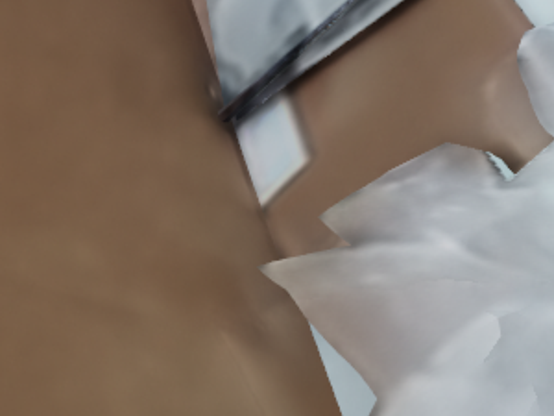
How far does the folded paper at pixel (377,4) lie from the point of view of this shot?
535 millimetres.
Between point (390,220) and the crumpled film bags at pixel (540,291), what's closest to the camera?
The crumpled film bags at pixel (540,291) sits closer.
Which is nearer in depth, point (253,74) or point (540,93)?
Closer: point (540,93)
